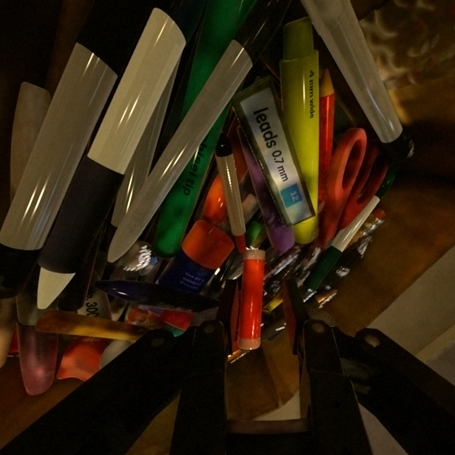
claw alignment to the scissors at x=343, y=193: 4.8 centimetres right, then 6.1 centimetres up
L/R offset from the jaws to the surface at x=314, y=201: 3.1 centimetres right
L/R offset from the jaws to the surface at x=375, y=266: 8.8 centimetres right
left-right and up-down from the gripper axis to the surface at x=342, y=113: 4.1 centimetres right, then 10.1 centimetres up
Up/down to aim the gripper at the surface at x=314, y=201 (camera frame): up
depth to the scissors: 11.1 centimetres
